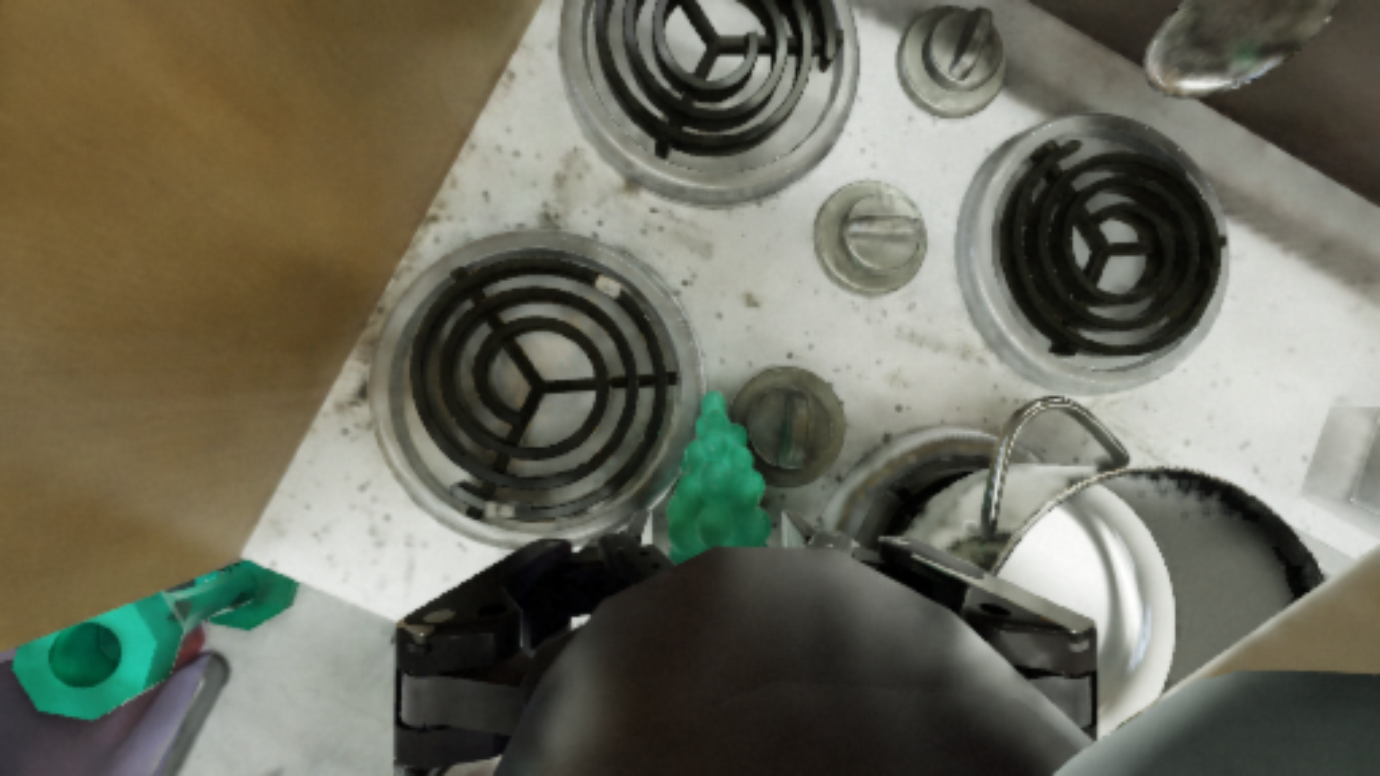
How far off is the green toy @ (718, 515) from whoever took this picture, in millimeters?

167 millimeters.

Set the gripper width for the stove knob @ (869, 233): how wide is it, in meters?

Looks like 0.04 meters.

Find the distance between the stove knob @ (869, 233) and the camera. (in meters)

0.20 meters from the camera.

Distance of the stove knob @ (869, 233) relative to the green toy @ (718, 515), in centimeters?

About 13 centimeters.

